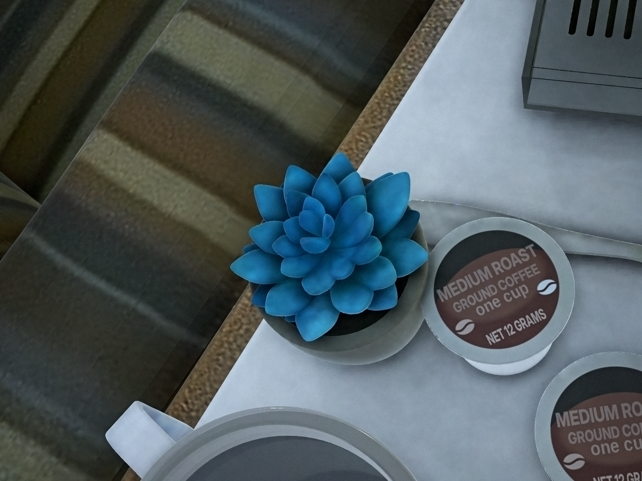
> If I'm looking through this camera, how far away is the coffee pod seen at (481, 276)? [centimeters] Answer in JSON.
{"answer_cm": 34.3}
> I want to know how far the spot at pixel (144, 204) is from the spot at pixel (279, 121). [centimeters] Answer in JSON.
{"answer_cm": 7.3}
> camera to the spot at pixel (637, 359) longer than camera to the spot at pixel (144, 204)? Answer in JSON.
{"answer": false}
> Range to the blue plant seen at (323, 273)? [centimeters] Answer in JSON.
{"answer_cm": 32.6}
